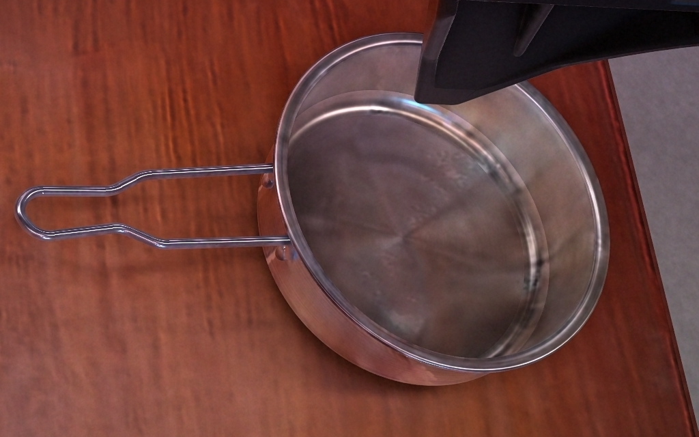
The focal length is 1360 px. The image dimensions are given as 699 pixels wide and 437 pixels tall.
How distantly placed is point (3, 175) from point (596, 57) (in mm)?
150

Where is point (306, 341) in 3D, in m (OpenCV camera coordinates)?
(-0.011, 0.032, 0.352)

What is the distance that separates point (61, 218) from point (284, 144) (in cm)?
5.9

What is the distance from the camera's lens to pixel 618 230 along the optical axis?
0.412m

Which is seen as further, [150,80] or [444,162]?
[444,162]

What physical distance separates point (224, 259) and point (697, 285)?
39.16 inches

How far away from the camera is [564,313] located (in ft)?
1.188

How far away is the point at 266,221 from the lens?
34.9 centimetres

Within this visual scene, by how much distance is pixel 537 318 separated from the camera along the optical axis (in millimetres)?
380

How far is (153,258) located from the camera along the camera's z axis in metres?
0.344

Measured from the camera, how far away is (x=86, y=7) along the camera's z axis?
369 mm

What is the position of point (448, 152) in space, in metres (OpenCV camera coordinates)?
(0.029, -0.019, 0.397)

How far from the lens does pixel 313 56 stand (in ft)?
1.291

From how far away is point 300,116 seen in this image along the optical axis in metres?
0.376

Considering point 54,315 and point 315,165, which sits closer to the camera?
point 54,315

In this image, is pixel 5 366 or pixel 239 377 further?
pixel 239 377

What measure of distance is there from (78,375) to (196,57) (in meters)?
0.101
